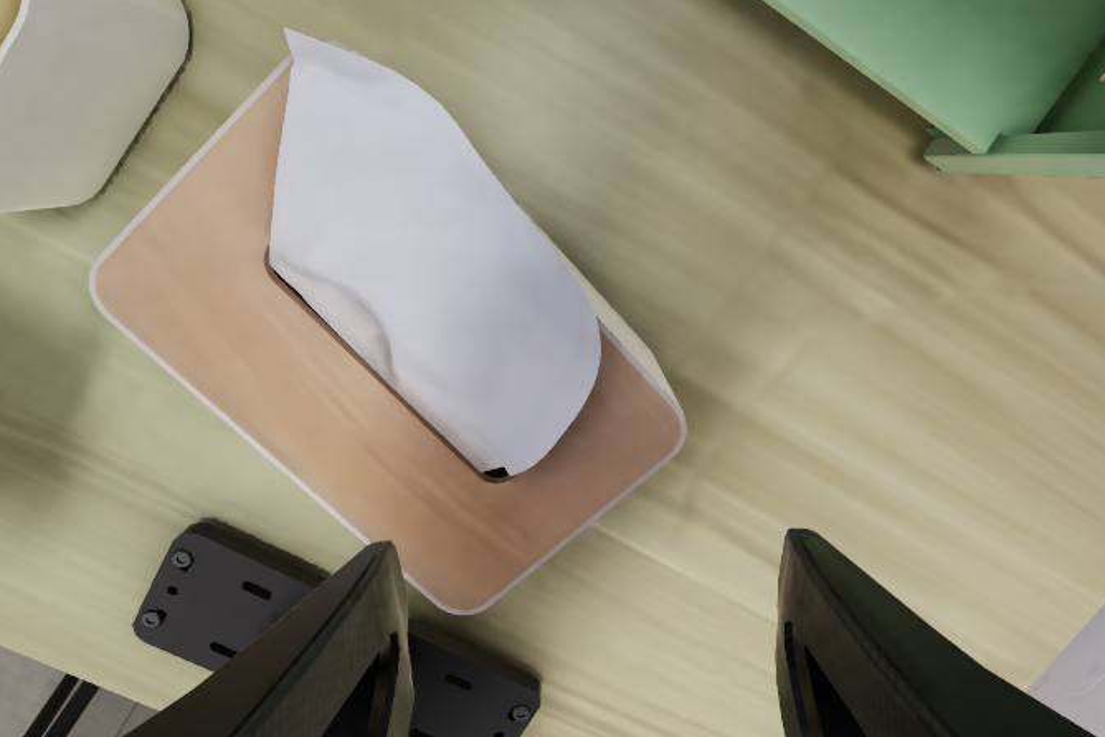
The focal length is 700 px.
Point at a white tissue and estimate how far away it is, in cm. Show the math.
Location: (412, 197)
Edge pixels: (284, 118), (582, 406)
Size in the image = sqrt((582 - 284)^2 + (406 - 118)^2) = 414 px
Physical size ≈ 12.2 cm
Depth = focal length * physical size / size in the image = 700 * 12.2 / 414 = 20.6 cm
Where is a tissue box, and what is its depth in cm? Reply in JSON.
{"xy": [121, 23], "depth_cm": 24.1}
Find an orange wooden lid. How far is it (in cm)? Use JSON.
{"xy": [423, 498], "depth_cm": 25.5}
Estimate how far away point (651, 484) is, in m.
0.352
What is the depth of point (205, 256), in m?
0.227
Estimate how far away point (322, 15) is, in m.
0.285
